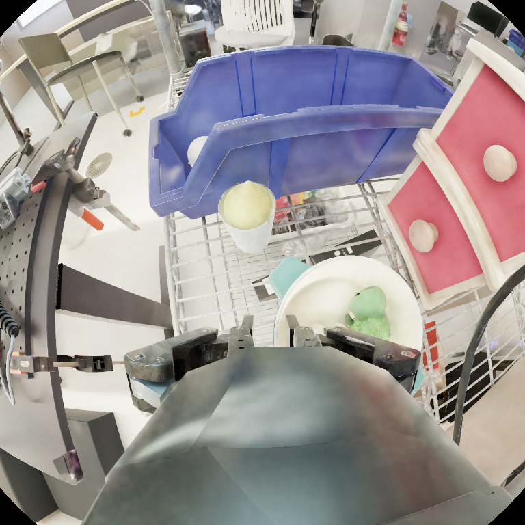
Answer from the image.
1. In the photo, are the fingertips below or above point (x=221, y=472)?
above
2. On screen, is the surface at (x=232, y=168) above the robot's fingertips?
yes
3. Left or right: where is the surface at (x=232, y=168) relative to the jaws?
left
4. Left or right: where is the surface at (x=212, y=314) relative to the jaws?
left
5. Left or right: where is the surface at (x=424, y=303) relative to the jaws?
right
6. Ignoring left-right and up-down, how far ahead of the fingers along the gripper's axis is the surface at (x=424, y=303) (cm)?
4.3
